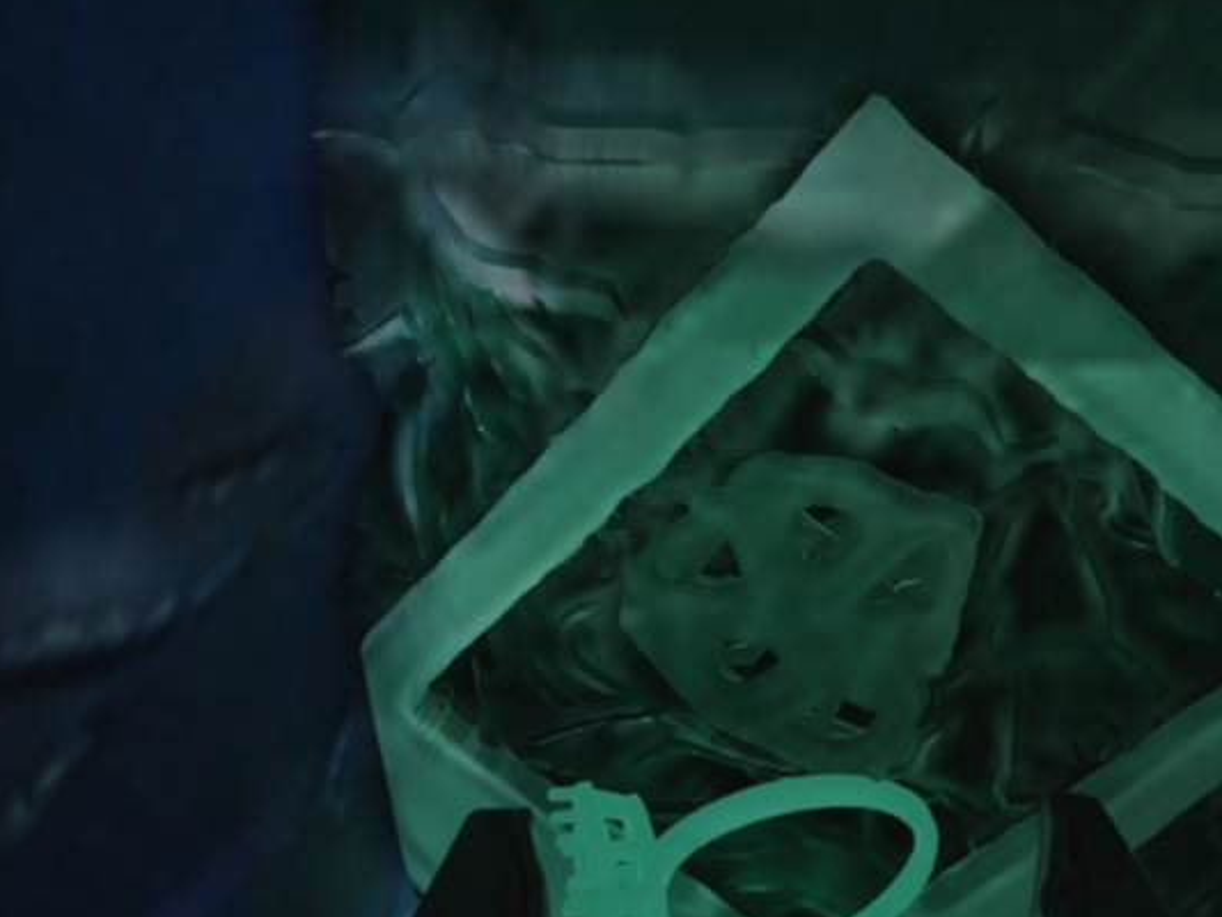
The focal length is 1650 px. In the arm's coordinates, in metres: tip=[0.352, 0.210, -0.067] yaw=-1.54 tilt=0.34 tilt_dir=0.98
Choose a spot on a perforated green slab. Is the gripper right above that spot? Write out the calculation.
Perforated green slab: at (778, 535)
Going straight down, the gripper lands at: (827, 797)
Offset right in the picture: about -0.002 m
Offset up in the picture: about 0.030 m
Picture right, in the arm's axes = (cos(yaw), sin(yaw)) = (cos(-1.54), sin(-1.54)) = (0.031, -1.000)
Picture up, in the arm's axes = (-sin(yaw), cos(yaw)) = (1.000, 0.031)
Move = offset right * picture right + offset up * picture up = -0.002 * (0.031, -1.000) + 0.030 * (1.000, 0.031) = (0.030, 0.003) m
Goal = tip + move = (0.352, 0.210) + (0.030, 0.003) = (0.382, 0.213) m
Length of the move = sqrt(0.030^2 + 0.003^2) = 0.030 m
Lined up (within 0.02 m)? 0.030 >= 0.02, so no
